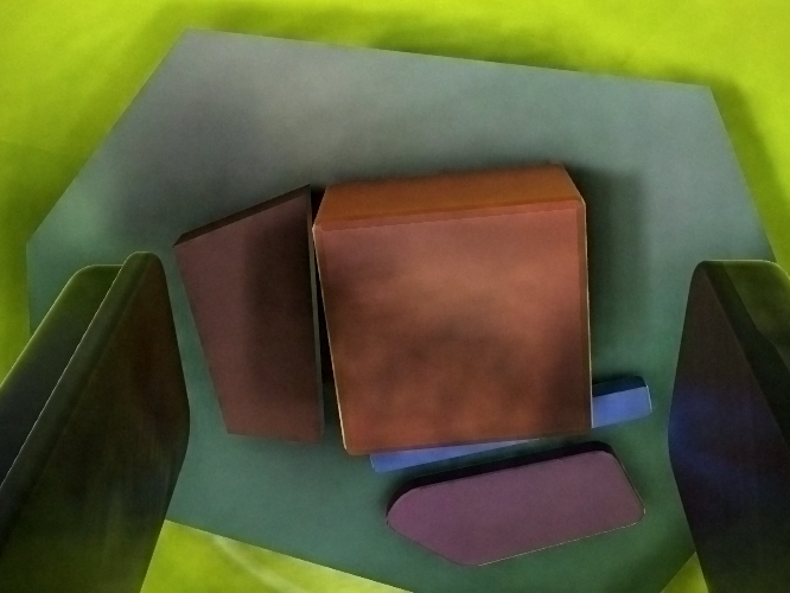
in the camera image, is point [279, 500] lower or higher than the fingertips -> lower
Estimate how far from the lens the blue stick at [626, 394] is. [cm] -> 10.1
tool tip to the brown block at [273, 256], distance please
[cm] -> 2.2
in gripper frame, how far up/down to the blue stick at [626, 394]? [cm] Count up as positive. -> -1.6
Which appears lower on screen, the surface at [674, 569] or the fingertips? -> the surface at [674, 569]
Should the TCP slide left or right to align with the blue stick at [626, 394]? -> right
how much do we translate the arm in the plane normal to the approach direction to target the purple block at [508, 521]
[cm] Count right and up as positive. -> (0.9, -3.3)
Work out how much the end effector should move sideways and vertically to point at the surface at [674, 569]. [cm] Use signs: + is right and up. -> (3.0, -4.3)
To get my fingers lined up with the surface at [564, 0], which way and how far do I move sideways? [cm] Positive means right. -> 1.6
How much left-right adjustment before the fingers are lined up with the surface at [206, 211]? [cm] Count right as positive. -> -2.4
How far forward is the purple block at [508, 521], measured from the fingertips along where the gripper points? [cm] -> 1.0
